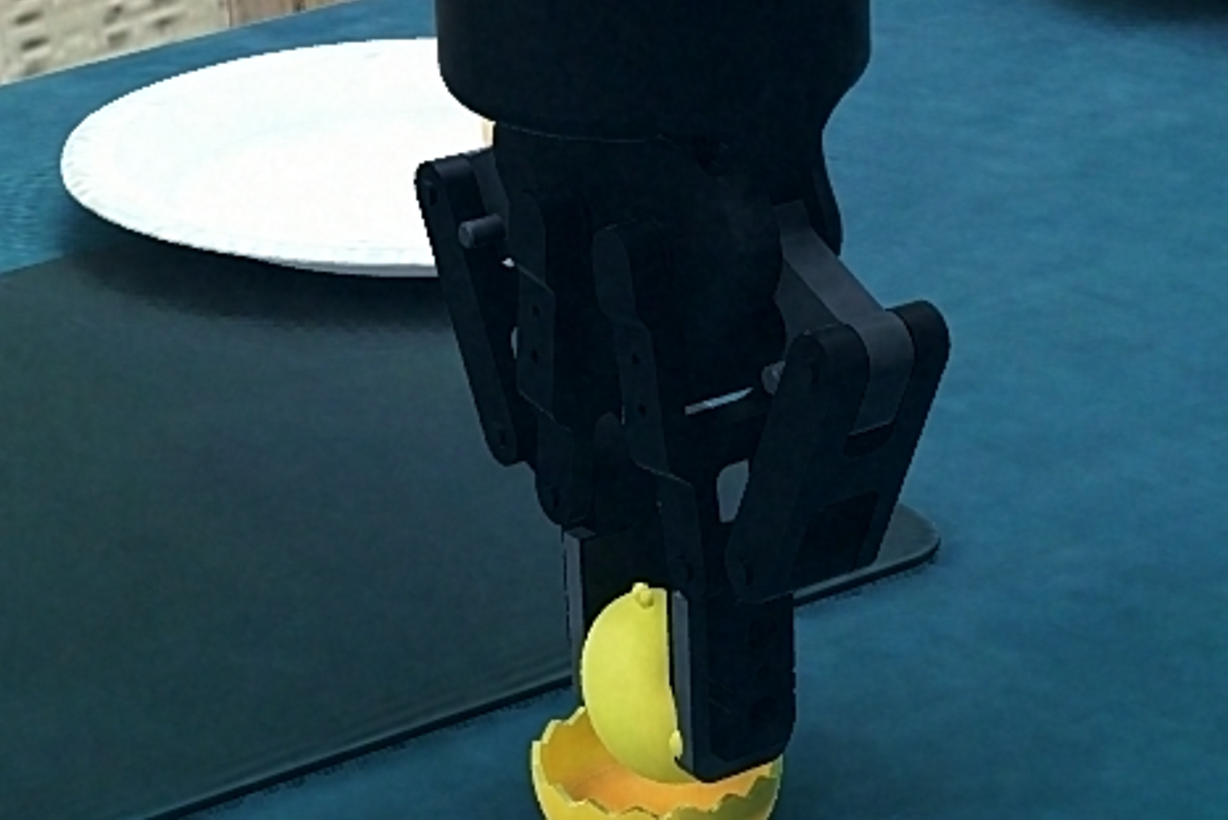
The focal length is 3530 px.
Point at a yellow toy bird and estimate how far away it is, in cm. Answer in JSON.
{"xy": [615, 644], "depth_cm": 64.0}
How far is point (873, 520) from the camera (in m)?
0.602
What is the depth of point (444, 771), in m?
0.692
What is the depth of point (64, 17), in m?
1.476
